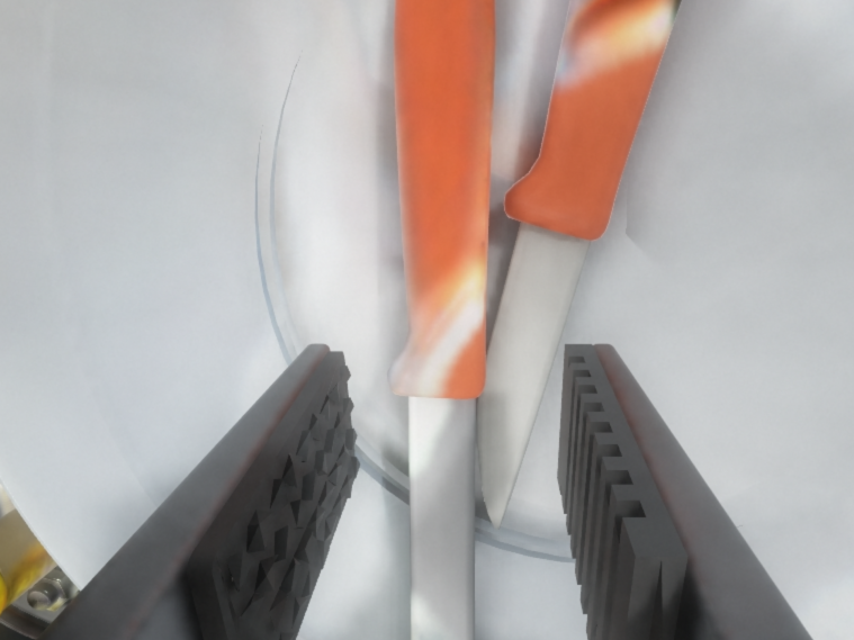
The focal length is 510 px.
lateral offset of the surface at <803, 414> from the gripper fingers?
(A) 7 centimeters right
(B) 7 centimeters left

(A) 7 centimeters right

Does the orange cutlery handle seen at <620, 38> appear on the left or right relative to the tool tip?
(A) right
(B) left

(A) right

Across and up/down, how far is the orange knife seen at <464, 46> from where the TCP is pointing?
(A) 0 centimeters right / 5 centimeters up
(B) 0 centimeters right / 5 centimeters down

(A) 0 centimeters right / 5 centimeters up

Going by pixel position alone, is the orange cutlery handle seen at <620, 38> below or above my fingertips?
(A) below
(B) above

(B) above

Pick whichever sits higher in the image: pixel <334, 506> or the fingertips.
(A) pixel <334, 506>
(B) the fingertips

(B) the fingertips

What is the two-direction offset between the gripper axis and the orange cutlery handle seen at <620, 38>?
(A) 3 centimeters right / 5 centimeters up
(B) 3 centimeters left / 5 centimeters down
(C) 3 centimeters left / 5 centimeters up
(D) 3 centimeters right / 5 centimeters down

(A) 3 centimeters right / 5 centimeters up

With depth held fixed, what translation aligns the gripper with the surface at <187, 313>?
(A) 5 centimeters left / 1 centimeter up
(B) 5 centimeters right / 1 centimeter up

(A) 5 centimeters left / 1 centimeter up

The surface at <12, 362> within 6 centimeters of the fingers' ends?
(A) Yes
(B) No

(B) No

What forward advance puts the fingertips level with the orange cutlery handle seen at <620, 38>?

2 centimeters.

